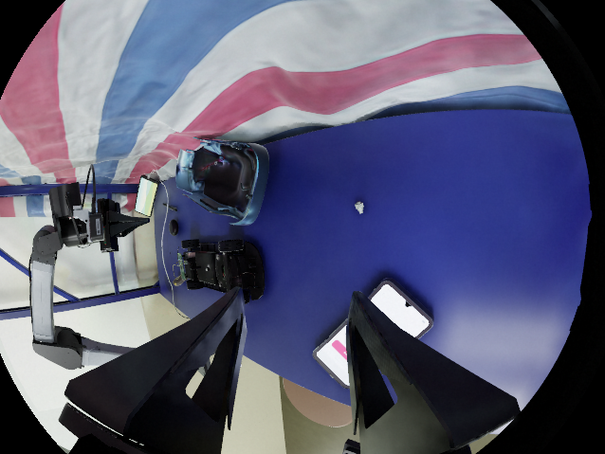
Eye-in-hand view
Depth reading at the black electronic gadget at [242, 271] (cm)? Leave out the unit.
=> 35.6
I need to know which is nearer the camera, the charging phone at [150, 189] or the spot at [215, 48].
=> spot at [215, 48]
Give the range difference of the spot at [245, 182] relative to the spot at [526, 150]. (in cm) Leave out the unit.
=> 19.5
Please determine how far apart the spot at [215, 48] and the charging phone at [150, 189] are. (in cm) Leave out the unit.
=> 66.2
Tell me the distance between the camera and the spot at [138, 274]. (in cm) Leave out the unit.
=> 72.0
